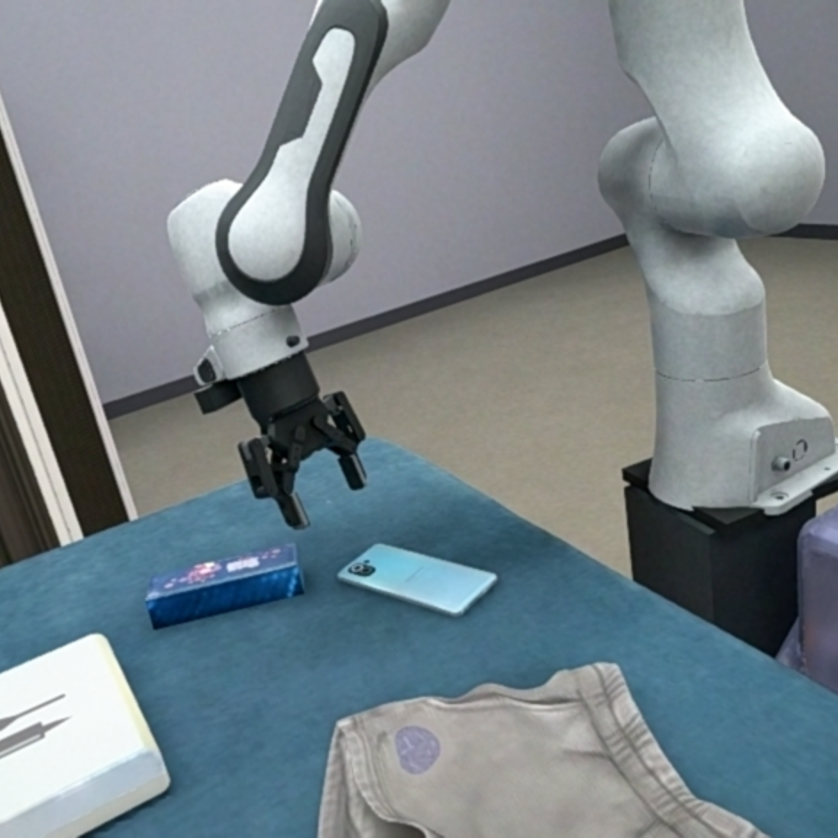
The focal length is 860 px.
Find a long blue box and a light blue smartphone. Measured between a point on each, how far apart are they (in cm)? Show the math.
Long blue box: at (261, 575), depth ~ 89.3 cm
Light blue smartphone: at (440, 576), depth ~ 87.2 cm
Offset across the image ~ 18.4 cm
Depth offset = 89.3 - 87.2 = 2.1 cm
Distance = sqrt(offset across the image**2 + depth offset**2) = sqrt(18.4**2 + 2.1**2) = 18.5 cm
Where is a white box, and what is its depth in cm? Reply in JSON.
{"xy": [66, 713], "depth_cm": 71.5}
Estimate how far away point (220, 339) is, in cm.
82.8
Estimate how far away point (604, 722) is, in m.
0.63
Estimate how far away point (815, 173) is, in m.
0.72
